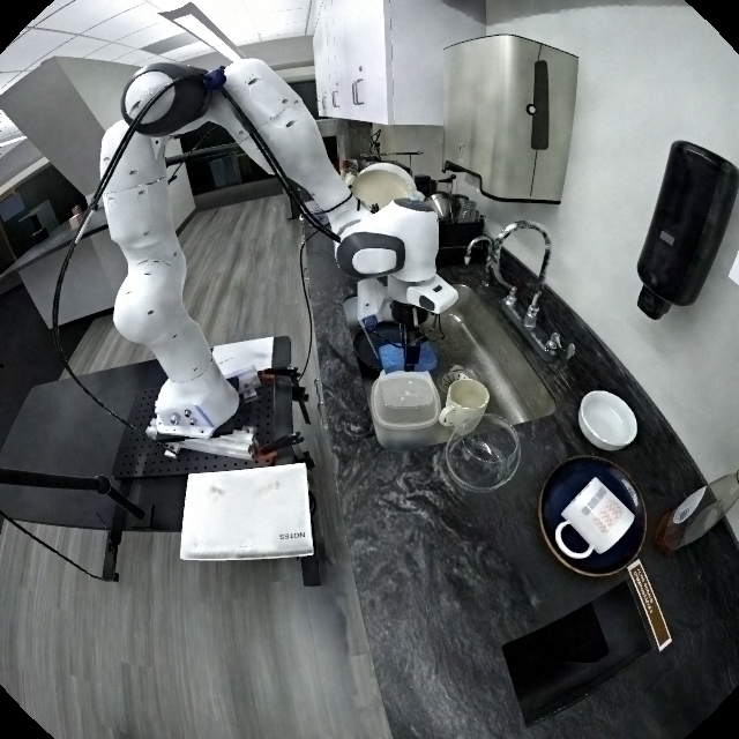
| the wall cupboard door near <380, 52> depth beyond the white mug near <601, 506> | 29.1 centimetres. |
| depth reading for the white bowl near <598, 410> | 58.7 centimetres. |
| distance camera to point <268, 372> | 86.7 centimetres. |
| dist the white bowl near <598, 410> to the white mug near <601, 506> | 28.0 centimetres. |
| farther item, point <514, 490> vs point <469, 191> | Point <469, 191>. |
